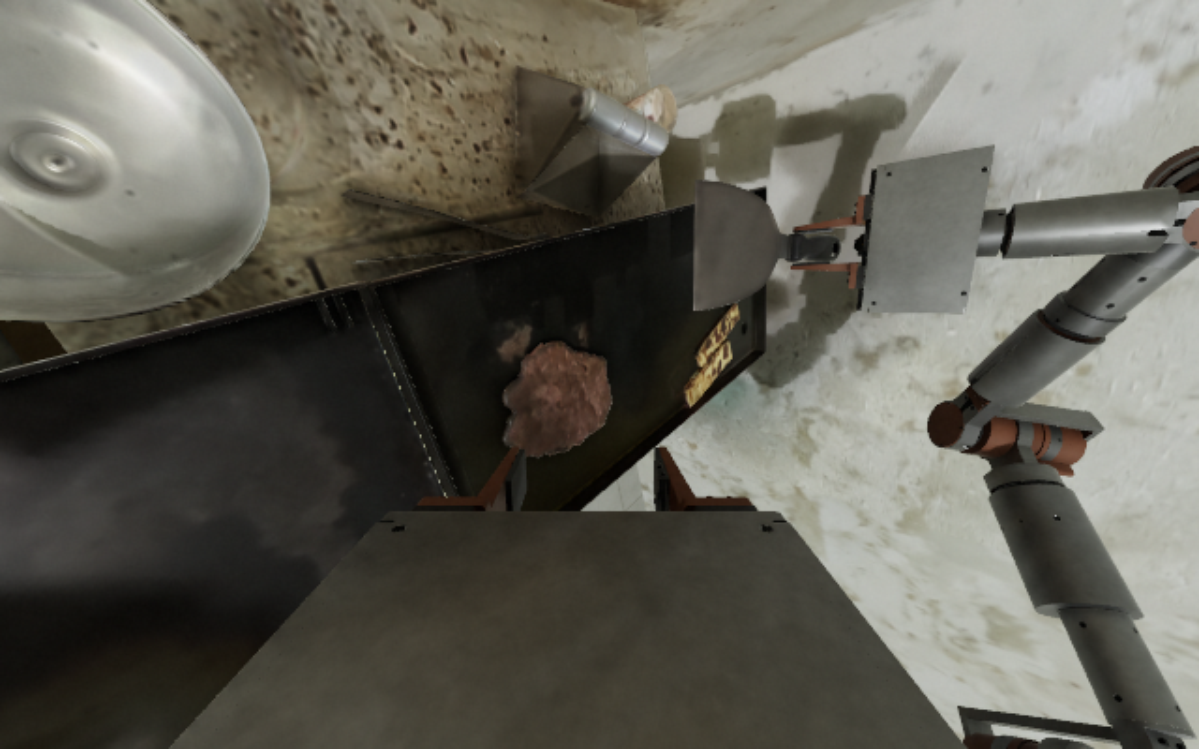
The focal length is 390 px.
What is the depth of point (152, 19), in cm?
18.9
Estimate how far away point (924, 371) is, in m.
0.905
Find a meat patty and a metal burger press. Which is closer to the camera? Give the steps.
Meat patty: at (546, 390), depth ≈ 37.5 cm
Metal burger press: at (600, 135), depth ≈ 47.7 cm
Comparison: 37.5 < 47.7
Answer: meat patty
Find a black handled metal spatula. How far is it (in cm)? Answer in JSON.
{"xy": [735, 225], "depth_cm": 37.7}
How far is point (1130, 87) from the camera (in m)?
0.586
